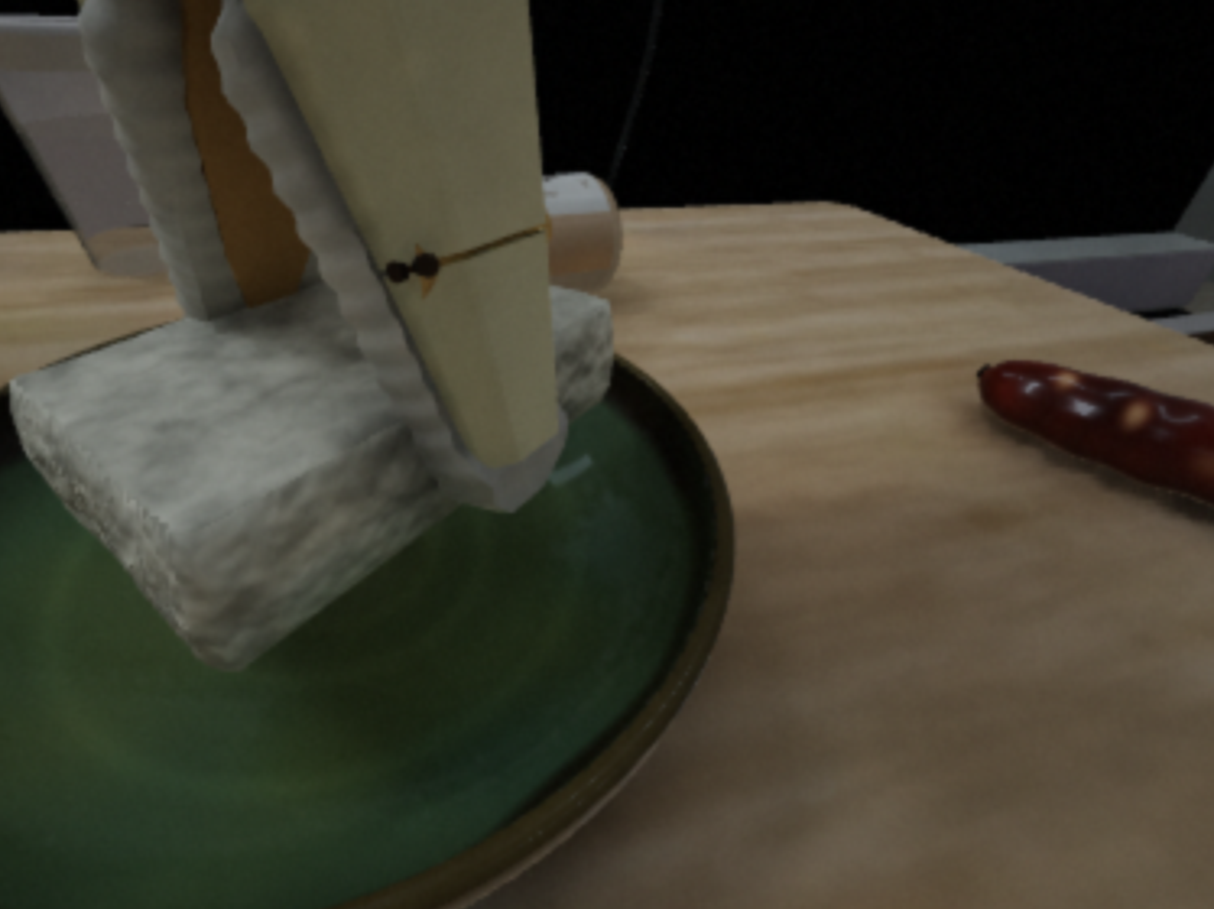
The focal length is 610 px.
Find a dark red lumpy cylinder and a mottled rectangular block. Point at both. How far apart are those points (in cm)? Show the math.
Dark red lumpy cylinder: at (1144, 439), depth ≈ 22.0 cm
Mottled rectangular block: at (232, 430), depth ≈ 9.8 cm
Difference across the image ≈ 27.2 cm
Depth difference = 22.0 - 9.8 = 12.2 cm
Distance = sqrt(difference across the image^2 + depth difference^2) = sqrt(27.2^2 + 12.2^2) = 29.8 cm
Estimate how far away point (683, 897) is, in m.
0.12
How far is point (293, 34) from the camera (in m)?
0.07
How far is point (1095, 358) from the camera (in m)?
0.32
